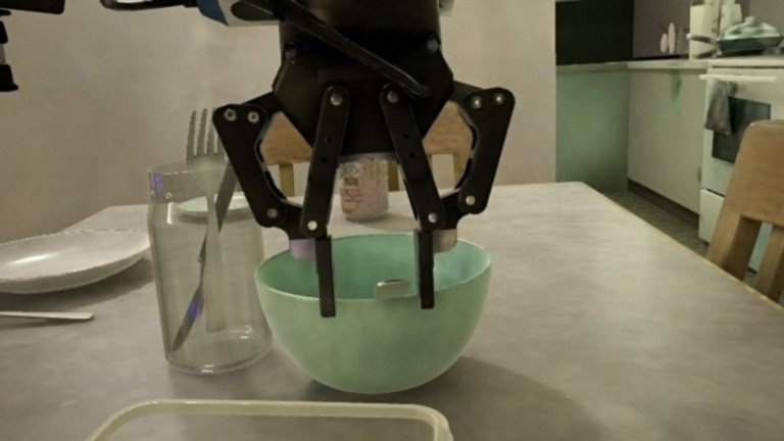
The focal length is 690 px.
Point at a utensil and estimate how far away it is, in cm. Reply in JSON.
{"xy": [389, 293], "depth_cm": 32.4}
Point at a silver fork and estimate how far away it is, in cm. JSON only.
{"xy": [210, 162], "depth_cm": 44.0}
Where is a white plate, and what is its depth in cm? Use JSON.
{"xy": [112, 253], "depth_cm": 77.1}
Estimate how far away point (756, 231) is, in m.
0.698
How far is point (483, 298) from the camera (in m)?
0.407
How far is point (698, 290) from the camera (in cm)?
57.2
